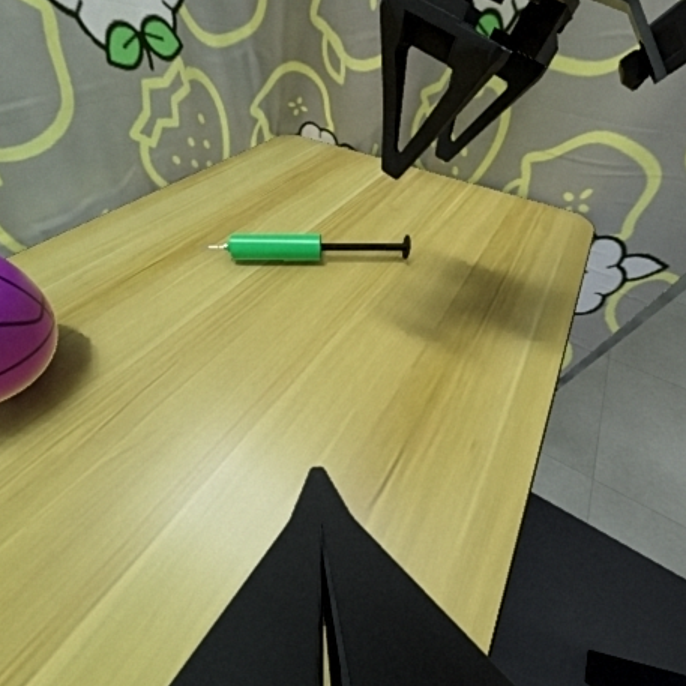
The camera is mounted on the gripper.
the 3d offset from hand to the green hand pump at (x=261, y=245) in hand frame
Measure in centimetres. Roughly is fine. Return JSON. Count right and up and forward as positive.
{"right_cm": -5, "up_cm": 7, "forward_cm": 31}
Test item: indicate whether the spot at (x=434, y=578) is located left or right of the gripper. Return JSON.
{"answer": "right"}
Next target the spot at (x=144, y=635): what gripper-frame move gets the fingertips there? Measure in centimetres. Roughly is fine. Return JSON. Positive means right and up and forward.
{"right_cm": -10, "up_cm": -13, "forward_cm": 2}
Am I, at my fingertips, closer than 30 cm to the spot at (x=303, y=431)? Return JSON.
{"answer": true}
Would the spot at (x=434, y=578) remain out ahead of the end effector after it moves 5 cm forward? Return JSON.
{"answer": false}
